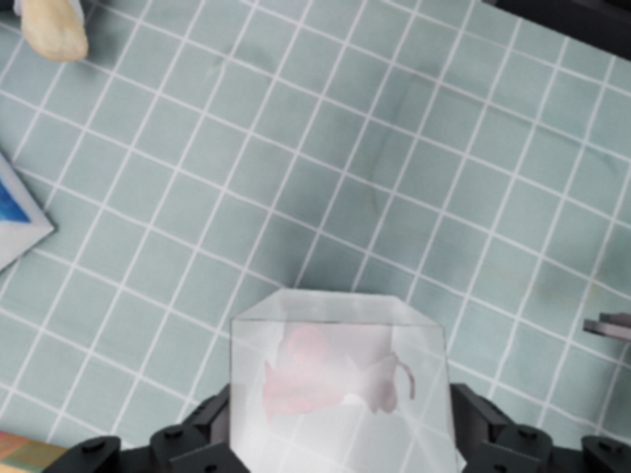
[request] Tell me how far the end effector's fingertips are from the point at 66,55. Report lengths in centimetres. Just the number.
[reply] 27.0
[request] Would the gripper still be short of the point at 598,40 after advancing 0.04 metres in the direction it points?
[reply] yes
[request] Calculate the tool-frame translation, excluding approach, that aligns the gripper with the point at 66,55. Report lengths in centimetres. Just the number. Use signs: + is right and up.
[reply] -18.0, 19.6
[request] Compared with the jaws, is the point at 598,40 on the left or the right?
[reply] right
